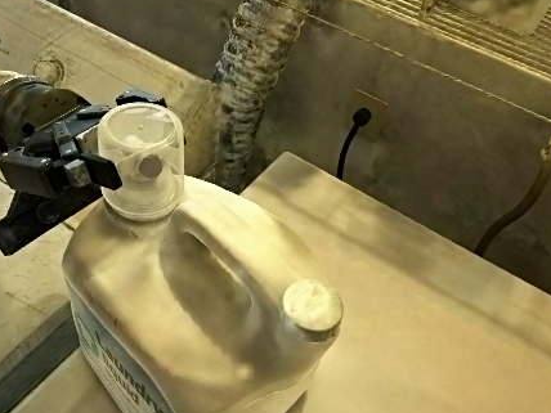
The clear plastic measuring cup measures 55 millimetres across.
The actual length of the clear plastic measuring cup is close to 82 millimetres.
